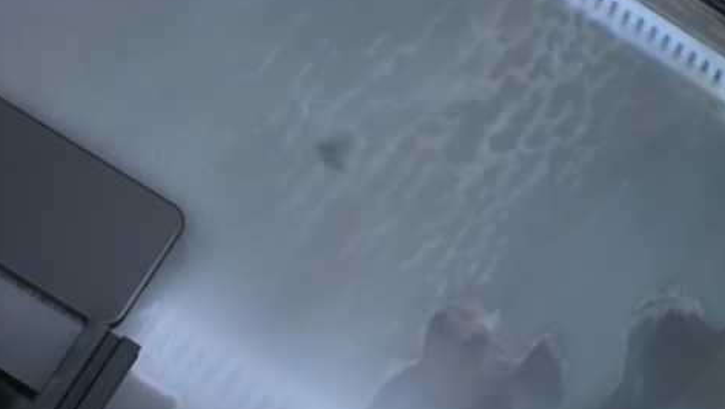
Along the viewing direction, how far away is the phone seen at x=49, y=225 (centimetres)? Use a full sentence. -> The depth of the phone seen at x=49, y=225 is 54.5 cm.
What's the camera depth reading for the spot at pixel x=503, y=269 (centimetres)? Use a full sentence. -> The camera is separated from the spot at pixel x=503, y=269 by 62.0 cm.
what is distance of the spot at pixel x=304, y=249 to the camera
Report lengths in centimetres. Use a full sentence. -> The z-distance from the camera to the spot at pixel x=304, y=249 is 59.0 cm.
Quick sanity check: the spot at pixel x=404, y=28 more than 100 cm out from the camera? Answer yes or no. -> No
Compute the depth of the spot at pixel x=304, y=322 in camera coordinates. Report lengths in centimetres. Use a full sentence. -> The range from the camera to the spot at pixel x=304, y=322 is 57.5 cm.
